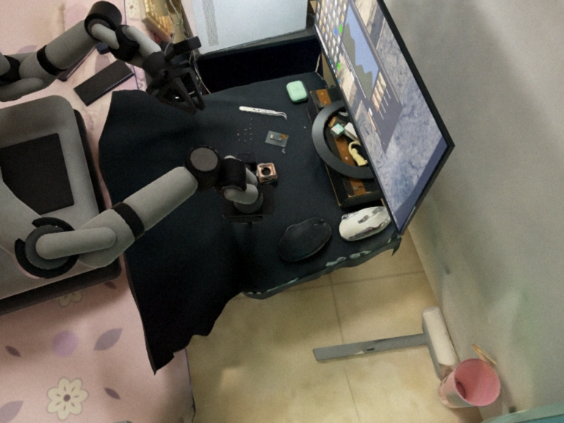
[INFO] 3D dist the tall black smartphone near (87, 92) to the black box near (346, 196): 33.6 inches
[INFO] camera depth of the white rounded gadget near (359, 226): 46.3 inches
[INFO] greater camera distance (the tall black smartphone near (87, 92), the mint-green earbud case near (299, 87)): the tall black smartphone
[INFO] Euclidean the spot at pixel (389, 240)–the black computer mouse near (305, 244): 7.8 inches
